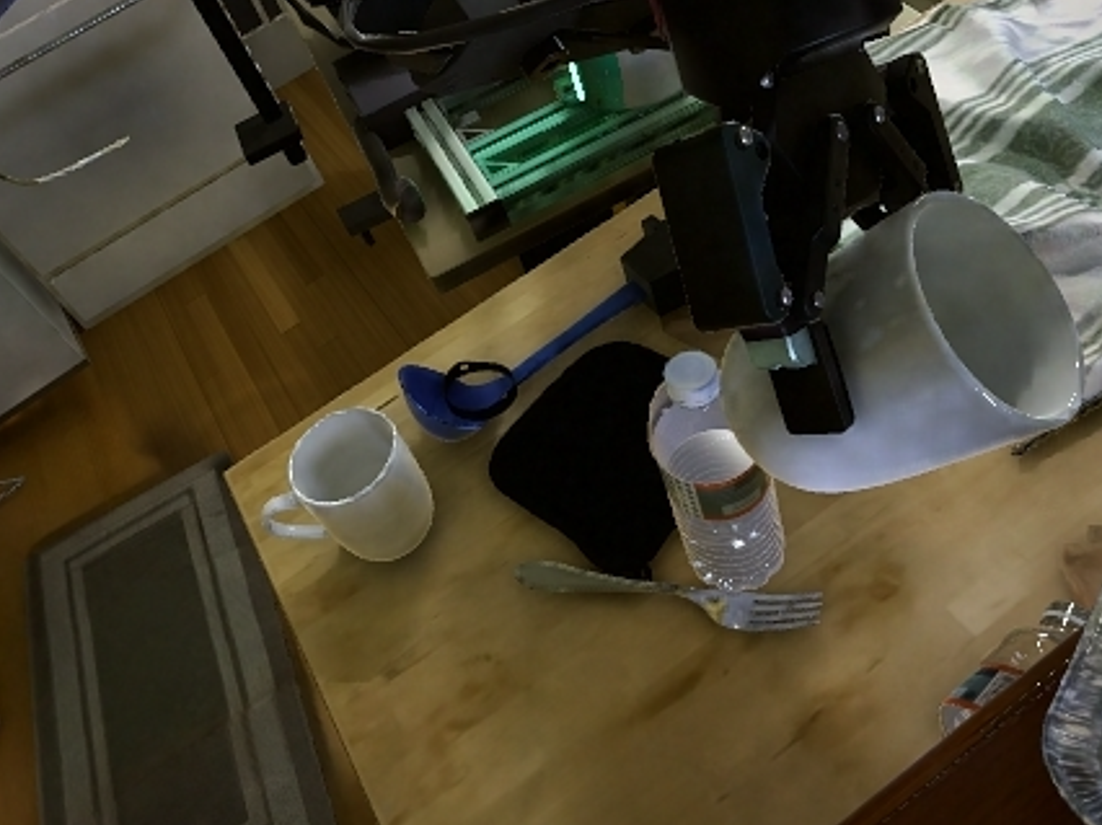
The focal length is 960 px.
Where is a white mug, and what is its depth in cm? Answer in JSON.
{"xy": [917, 288], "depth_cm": 28.0}
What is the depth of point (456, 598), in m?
0.682
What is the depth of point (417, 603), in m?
0.689
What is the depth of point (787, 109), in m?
0.297
